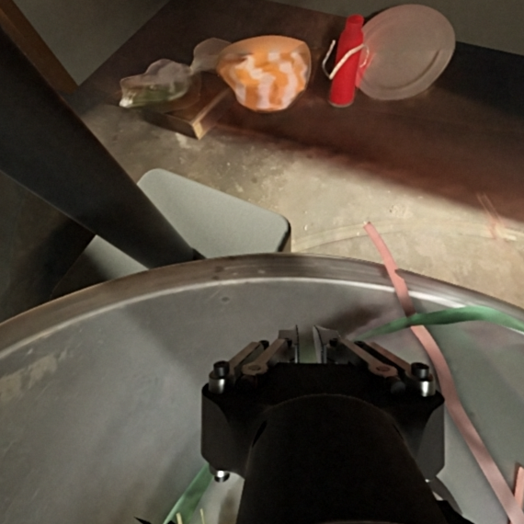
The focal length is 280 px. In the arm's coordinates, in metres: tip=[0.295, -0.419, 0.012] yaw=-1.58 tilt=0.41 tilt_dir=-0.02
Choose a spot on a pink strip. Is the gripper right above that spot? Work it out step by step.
Pink strip: pixel (447, 386)
Where the gripper would land: (302, 333)
Gap right in the picture ~ 0.116 m
Gap up in the picture ~ -0.042 m
Picture right, in the arm's axes = (cos(yaw), sin(yaw)) = (cos(-1.58), sin(-1.58)) = (-0.009, -1.000)
Picture up, in the arm's axes = (-sin(yaw), cos(yaw)) = (1.000, -0.009)
Move = gap right * picture right + gap up * picture up = 0.116 * (-0.009, -1.000) + (-0.042) * (1.000, -0.009) = (-0.043, -0.116) m
Target = tip + move = (0.295, -0.419) + (-0.043, -0.116) = (0.252, -0.535) m
Length of the move = sqrt((-0.043)**2 + (-0.116)**2) = 0.124 m
Lined up (within 0.02 m)? 0.124 >= 0.02, so no
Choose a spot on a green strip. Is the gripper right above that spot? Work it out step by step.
Green strip: pixel (468, 313)
Where the gripper would land: (302, 333)
Gap right in the picture ~ 0.142 m
Gap up in the picture ~ 0.015 m
Picture right, in the arm's axes = (cos(yaw), sin(yaw)) = (cos(-1.58), sin(-1.58)) = (-0.009, -1.000)
Picture up, in the arm's axes = (-sin(yaw), cos(yaw)) = (1.000, -0.009)
Move = gap right * picture right + gap up * picture up = 0.142 * (-0.009, -1.000) + 0.015 * (1.000, -0.009) = (0.014, -0.142) m
Target = tip + move = (0.295, -0.419) + (0.014, -0.142) = (0.309, -0.561) m
Length of the move = sqrt(0.014**2 + (-0.142)**2) = 0.143 m
Lined up (within 0.02 m)? 0.143 >= 0.02, so no
